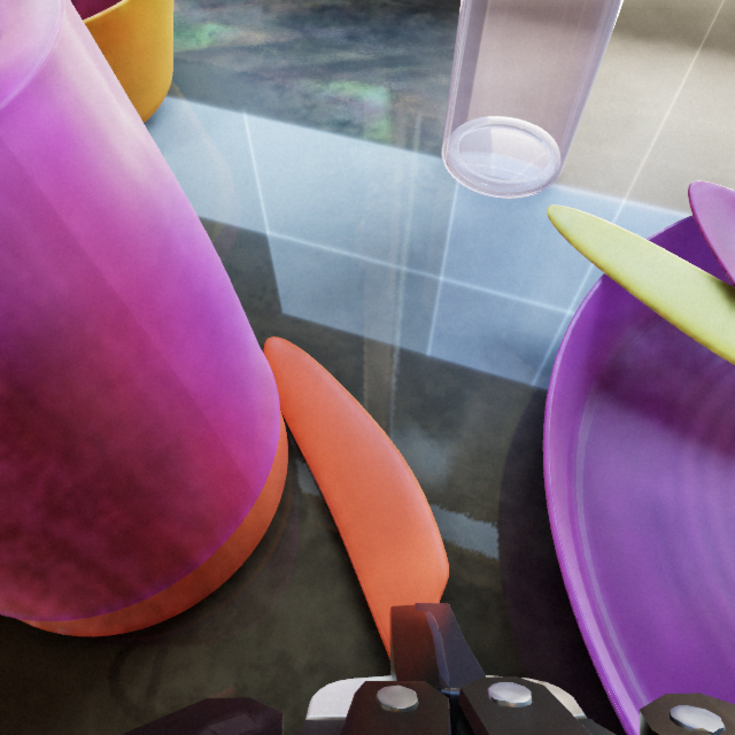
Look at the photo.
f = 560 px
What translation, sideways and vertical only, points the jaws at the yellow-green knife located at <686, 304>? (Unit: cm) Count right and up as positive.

[6.6, 7.3]

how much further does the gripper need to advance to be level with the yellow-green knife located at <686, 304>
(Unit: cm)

1.9

